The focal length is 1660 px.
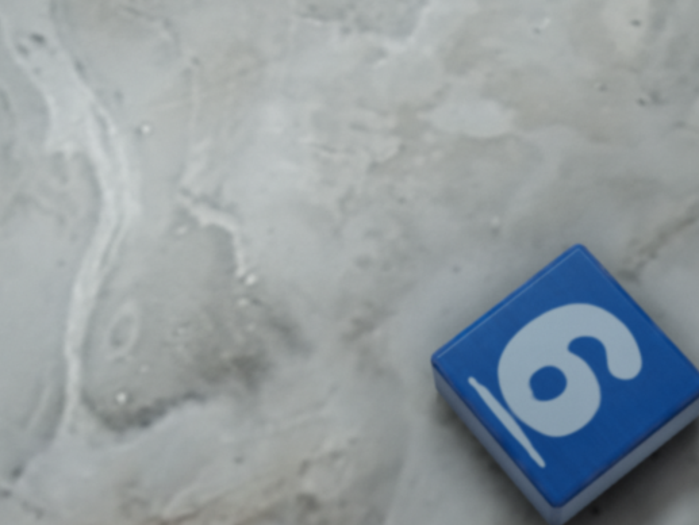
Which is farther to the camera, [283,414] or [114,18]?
[114,18]

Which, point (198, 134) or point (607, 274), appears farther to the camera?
point (198, 134)

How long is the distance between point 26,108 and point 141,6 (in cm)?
2.6

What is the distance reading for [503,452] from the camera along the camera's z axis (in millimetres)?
231

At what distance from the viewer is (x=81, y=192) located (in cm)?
26.5

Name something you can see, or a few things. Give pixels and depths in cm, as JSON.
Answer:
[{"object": "blue square block", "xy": [565, 401], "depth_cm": 23.0}]

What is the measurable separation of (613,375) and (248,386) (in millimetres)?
56

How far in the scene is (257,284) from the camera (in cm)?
25.7

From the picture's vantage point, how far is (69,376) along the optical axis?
0.834 feet

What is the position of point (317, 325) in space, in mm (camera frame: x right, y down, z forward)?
(-5, 10, 253)

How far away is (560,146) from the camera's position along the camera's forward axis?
260 millimetres

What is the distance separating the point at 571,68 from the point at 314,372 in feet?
0.209

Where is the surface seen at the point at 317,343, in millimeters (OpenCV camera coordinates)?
(-5, 12, 252)

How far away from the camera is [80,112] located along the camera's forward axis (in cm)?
27.0

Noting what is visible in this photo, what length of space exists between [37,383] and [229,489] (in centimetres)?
3.5

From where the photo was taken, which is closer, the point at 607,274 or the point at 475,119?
the point at 607,274

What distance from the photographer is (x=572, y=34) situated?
0.266 metres

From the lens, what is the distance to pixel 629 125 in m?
0.260
